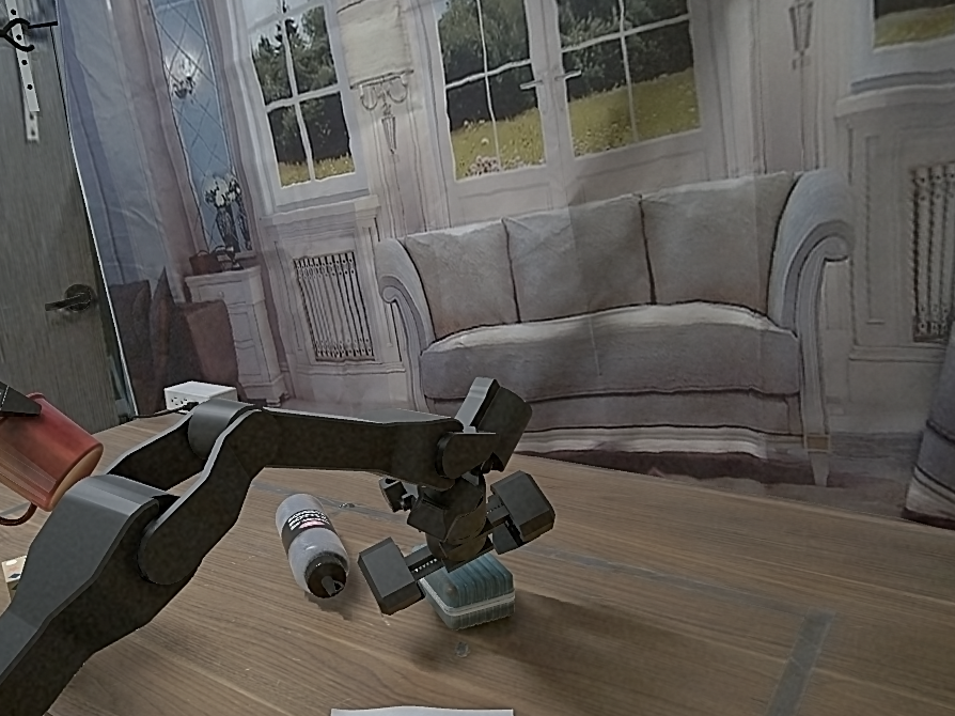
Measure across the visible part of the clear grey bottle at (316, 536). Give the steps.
Actual span ≈ 6.0 cm
Edge pixels: (285, 551), (334, 528)
Apparent span = √((334 - 285)² + (551 - 528)²) = 54 px
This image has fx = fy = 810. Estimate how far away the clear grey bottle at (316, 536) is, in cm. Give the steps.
Distance from the camera = focal length · actual span / apparent span = 810 · 6.0 / 54 = 90.0 cm
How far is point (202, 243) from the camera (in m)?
1.539
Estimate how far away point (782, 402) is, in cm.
98.7
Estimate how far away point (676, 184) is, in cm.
102.0
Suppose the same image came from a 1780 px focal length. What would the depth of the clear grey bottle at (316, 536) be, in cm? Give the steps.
Distance from the camera = focal length · actual span / apparent span = 1780 · 6.0 / 54 = 197.8 cm
